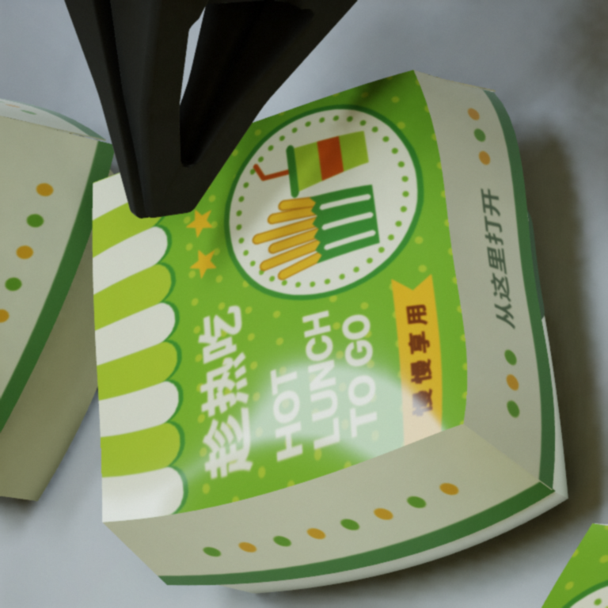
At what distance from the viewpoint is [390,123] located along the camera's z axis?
532 millimetres

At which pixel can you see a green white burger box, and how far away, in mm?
(408, 395), 504 mm

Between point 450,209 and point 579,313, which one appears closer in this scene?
point 450,209

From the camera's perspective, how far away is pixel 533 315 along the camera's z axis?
0.525 m

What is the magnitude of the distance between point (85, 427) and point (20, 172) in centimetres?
8.5

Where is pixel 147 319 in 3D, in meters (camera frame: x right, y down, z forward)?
(-0.041, 0.004, 0.550)

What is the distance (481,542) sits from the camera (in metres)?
0.563

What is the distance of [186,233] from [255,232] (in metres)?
0.022

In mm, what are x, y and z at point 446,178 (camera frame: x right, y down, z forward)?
(35, -31, 524)

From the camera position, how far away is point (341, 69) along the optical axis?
2.092ft

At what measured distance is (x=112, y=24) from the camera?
478 millimetres

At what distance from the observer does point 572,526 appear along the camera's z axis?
1.812ft

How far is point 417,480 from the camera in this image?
0.510 m

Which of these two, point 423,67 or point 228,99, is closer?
point 228,99

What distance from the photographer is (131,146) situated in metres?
0.496

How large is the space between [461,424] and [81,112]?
232mm

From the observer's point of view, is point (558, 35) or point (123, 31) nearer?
point (123, 31)

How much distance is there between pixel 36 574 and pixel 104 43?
8.18 inches
